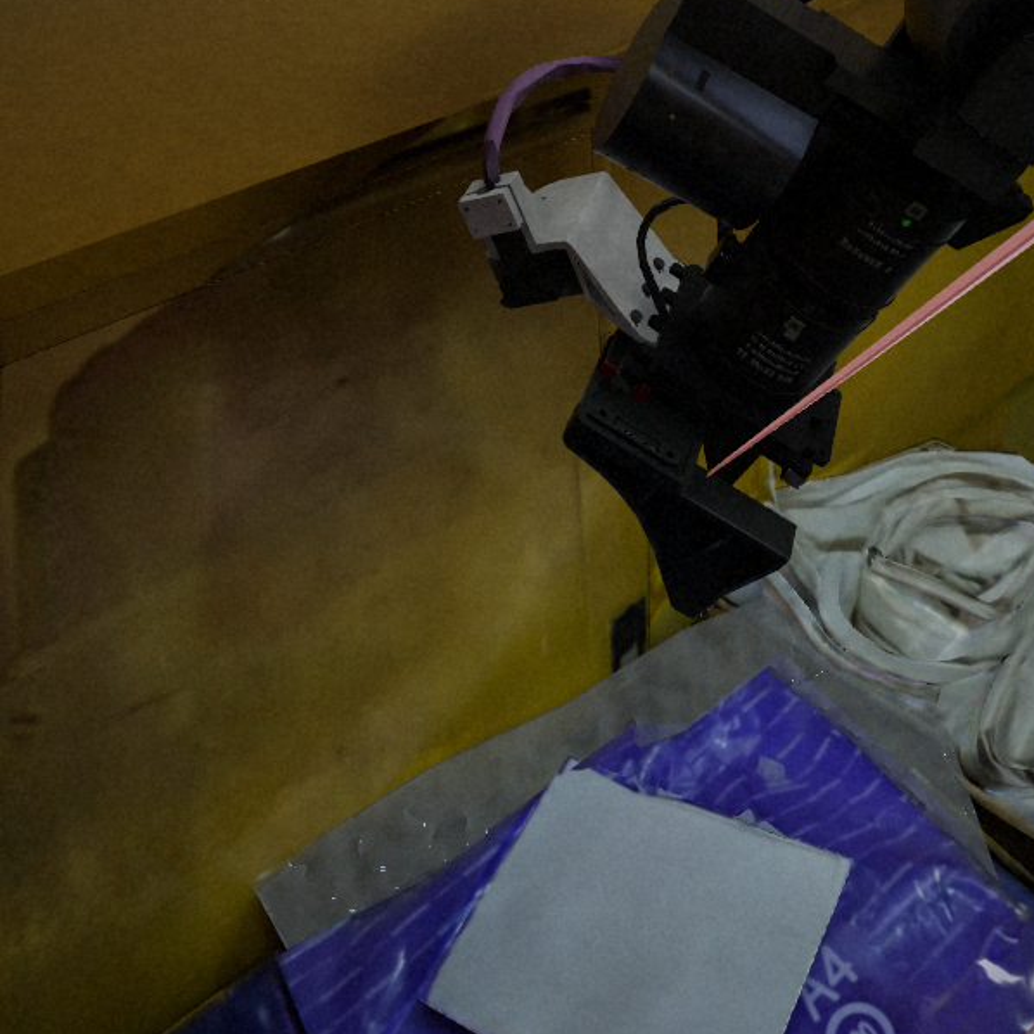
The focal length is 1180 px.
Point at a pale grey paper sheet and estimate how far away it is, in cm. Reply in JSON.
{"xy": [619, 993], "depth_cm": 67.3}
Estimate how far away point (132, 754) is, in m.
0.622
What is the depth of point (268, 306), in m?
0.549
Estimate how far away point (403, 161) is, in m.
0.558
